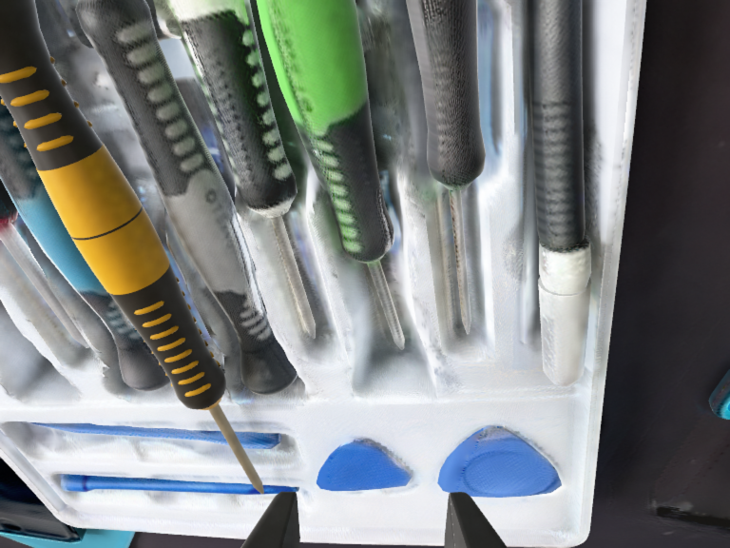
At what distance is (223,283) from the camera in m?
0.12

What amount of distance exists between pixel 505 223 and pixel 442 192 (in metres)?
0.01

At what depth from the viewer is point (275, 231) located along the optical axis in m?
0.12

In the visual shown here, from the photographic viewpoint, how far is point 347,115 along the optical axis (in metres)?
0.09

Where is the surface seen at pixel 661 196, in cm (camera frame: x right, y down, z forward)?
(6.4, -1.7, 11.7)

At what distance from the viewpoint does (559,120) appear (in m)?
0.09

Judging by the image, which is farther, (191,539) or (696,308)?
(191,539)

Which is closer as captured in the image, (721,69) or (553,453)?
(721,69)

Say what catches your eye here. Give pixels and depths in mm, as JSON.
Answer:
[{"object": "bright green screwdriver", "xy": [330, 47], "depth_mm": 84}, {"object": "black white screwdriver", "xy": [234, 74], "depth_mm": 96}, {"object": "small blue pry pick", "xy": [360, 467], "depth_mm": 157}, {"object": "grey screwdriver", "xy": [125, 54], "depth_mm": 92}, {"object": "black pen knife", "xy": [564, 75], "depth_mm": 89}, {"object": "dark green screwdriver", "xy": [444, 42], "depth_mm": 84}]

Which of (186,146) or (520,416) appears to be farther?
(520,416)

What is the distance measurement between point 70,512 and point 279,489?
0.290 ft

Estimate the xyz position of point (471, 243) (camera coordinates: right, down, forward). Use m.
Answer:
(0.023, -0.007, 0.117)

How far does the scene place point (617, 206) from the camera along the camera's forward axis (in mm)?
98

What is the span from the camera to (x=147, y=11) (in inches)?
3.66

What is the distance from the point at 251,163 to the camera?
0.346 feet

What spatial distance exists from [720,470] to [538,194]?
12.7 cm

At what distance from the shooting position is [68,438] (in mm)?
181

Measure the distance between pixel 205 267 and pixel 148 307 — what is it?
14mm
